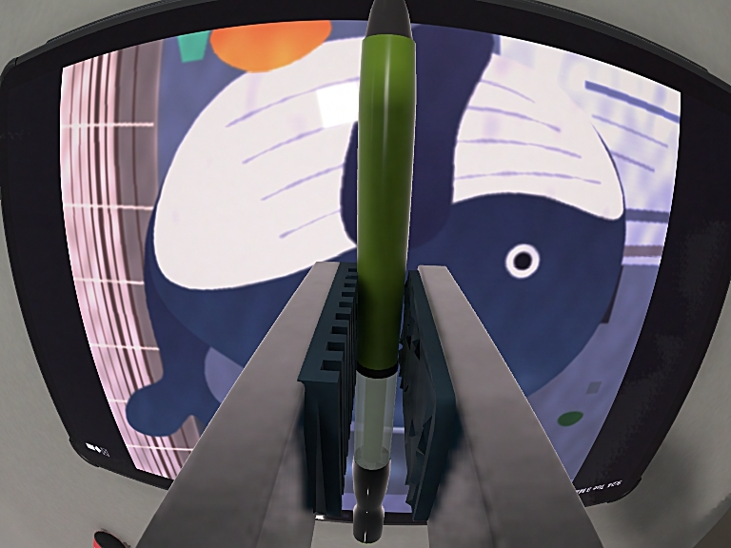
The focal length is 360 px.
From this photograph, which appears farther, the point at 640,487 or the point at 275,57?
the point at 640,487

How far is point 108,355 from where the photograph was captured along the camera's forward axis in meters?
0.093

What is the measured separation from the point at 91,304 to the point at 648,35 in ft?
0.611

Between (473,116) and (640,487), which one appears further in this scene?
(640,487)

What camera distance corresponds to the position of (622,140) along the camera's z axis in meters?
0.068

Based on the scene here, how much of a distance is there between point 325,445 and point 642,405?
117 millimetres

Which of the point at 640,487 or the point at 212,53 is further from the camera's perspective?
the point at 640,487

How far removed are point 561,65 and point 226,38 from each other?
0.247 feet

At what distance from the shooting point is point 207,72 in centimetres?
6.7

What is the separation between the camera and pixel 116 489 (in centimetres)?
13.9

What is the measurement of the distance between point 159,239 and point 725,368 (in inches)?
8.79

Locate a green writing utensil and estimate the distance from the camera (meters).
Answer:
(384, 110), 0.054 meters

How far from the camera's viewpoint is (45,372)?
9.9 centimetres

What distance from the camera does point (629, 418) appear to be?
0.310 feet

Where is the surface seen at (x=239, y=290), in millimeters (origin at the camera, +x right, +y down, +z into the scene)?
(-30, 4, 84)

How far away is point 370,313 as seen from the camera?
0.216 feet

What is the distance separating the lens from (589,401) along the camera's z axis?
0.092 metres

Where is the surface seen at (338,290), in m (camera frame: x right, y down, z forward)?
(-0.004, 0.003, 0.057)
